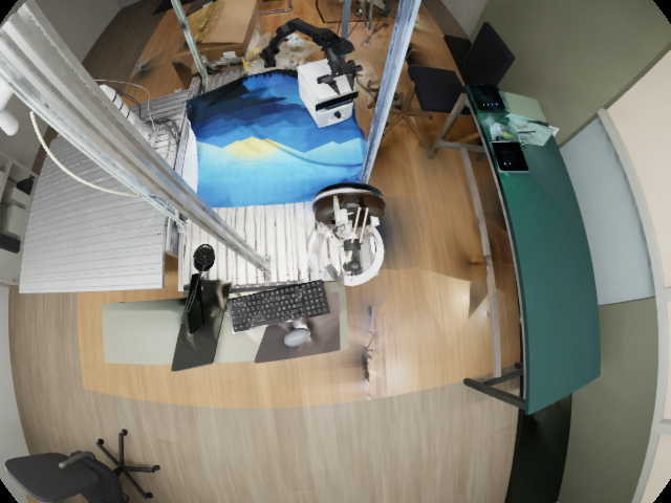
The distance from the keyboard seen at (246, 318) to the laptop seen at (201, 341) is 0.21 m.
The direct distance between the mouse seen at (299, 335) and point (236, 167) works out to 0.75 m.
The depth gap between the mouse seen at (299, 335) and the farther point (371, 419) is 0.61 m.
The image puts point (49, 216) at a depth of 0.96 m.
From where the picture was taken, the laptop seen at (201, 341) is about 0.94 m away.
The depth at point (304, 262) is 1.05 m.
